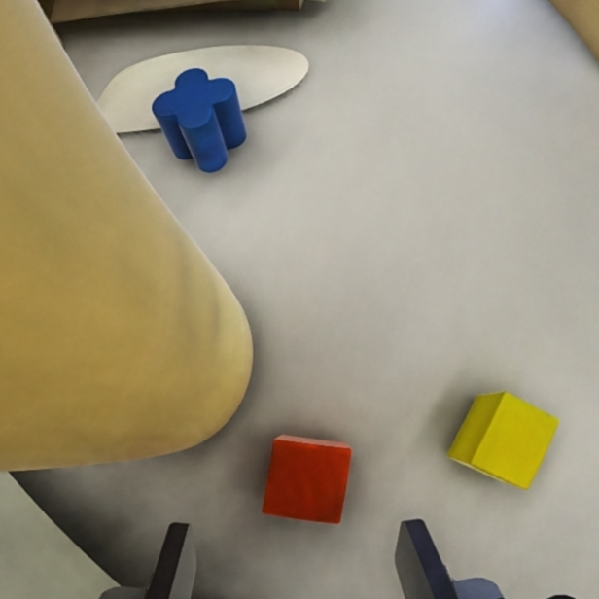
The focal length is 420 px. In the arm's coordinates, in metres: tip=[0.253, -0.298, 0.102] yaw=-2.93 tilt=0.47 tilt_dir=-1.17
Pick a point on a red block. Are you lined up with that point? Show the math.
Red block: at (323, 470)
Spot straight below the gripper: (303, 505)
Gap right in the picture ≈ 0.009 m
Gap up in the picture ≈ 0.021 m
Picture right, in the arm's axes = (cos(yaw), sin(yaw)) = (cos(-2.93), sin(-2.93)) = (-0.978, -0.210)
Picture up, in the arm's axes = (-sin(yaw), cos(yaw)) = (0.210, -0.978)
Move = gap right · picture right + gap up · picture up = 0.009 · (-0.978, -0.210) + 0.021 · (0.210, -0.978) = (-0.004, -0.022) m
Goal = tip + move = (0.253, -0.298) + (-0.004, -0.022) = (0.249, -0.320) m
Distance to move = √((-0.004)² + (-0.022)²) = 0.022 m
Lined up (within 0.02 m)? 0.022 ≥ 0.02, so no
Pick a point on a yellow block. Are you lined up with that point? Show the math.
Yellow block: at (518, 428)
Spot straight below the gripper: (303, 505)
Gap right in the picture ≈ 0.084 m
Gap up in the picture ≈ 0.030 m
Picture right, in the arm's axes = (cos(yaw), sin(yaw)) = (cos(-2.93), sin(-2.93)) = (-0.978, -0.210)
Picture up, in the arm's axes = (-sin(yaw), cos(yaw)) = (0.210, -0.978)
Move = gap right · picture right + gap up · picture up = 0.084 · (-0.978, -0.210) + 0.030 · (0.210, -0.978) = (-0.076, -0.047) m
Goal = tip + move = (0.253, -0.298) + (-0.076, -0.047) = (0.177, -0.345) m
Distance to move = √((-0.076)² + (-0.047)²) = 0.089 m
Lined up (within 0.02 m)? 0.089 ≥ 0.02, so no
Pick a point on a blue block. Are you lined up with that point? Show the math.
Blue block: at (190, 108)
Spot straight below the gripper: (303, 505)
Gap right in the picture ≈ -0.050 m
Gap up in the picture ≈ 0.177 m
Picture right, in the arm's axes = (cos(yaw), sin(yaw)) = (cos(-2.93), sin(-2.93)) = (-0.978, -0.210)
Picture up, in the arm's axes = (-sin(yaw), cos(yaw)) = (0.210, -0.978)
Move = gap right · picture right + gap up · picture up = -0.050 · (-0.978, -0.210) + 0.177 · (0.210, -0.978) = (0.086, -0.163) m
Goal = tip + move = (0.253, -0.298) + (0.086, -0.163) = (0.339, -0.461) m
Distance to move = √(0.086² + (-0.163)²) = 0.184 m
Lined up (within 0.02 m)? 0.184 ≥ 0.02, so no
